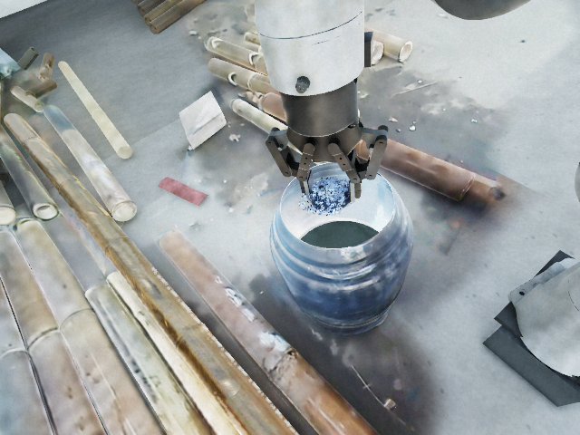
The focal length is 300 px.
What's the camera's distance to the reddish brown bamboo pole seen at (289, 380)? ~57.7 centimetres
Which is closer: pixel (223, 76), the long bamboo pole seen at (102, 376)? the long bamboo pole seen at (102, 376)
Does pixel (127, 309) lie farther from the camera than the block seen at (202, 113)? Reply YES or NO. NO
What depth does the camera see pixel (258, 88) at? ~126.5 centimetres
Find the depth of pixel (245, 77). ~130.1 centimetres
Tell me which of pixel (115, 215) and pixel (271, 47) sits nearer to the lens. pixel (271, 47)
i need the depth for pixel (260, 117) ~112.9 centimetres
